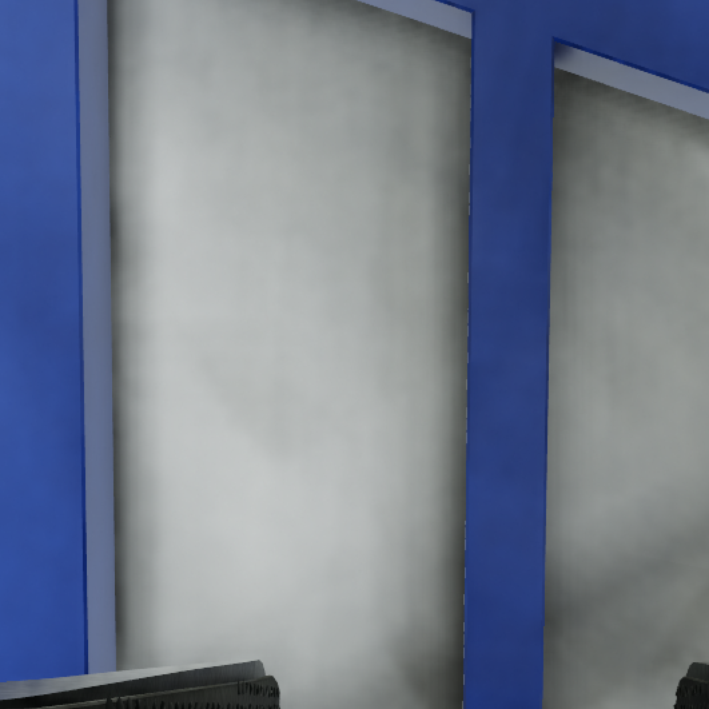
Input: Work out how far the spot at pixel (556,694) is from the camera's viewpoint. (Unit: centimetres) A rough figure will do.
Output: 14 centimetres
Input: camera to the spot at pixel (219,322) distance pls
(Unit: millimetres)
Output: 133 millimetres
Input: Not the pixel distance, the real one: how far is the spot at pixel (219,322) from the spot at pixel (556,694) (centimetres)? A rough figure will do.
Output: 6 centimetres
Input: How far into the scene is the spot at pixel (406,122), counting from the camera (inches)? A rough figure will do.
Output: 5 inches
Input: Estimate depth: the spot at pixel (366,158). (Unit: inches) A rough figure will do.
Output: 5 inches
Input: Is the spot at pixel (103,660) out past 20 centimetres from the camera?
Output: no
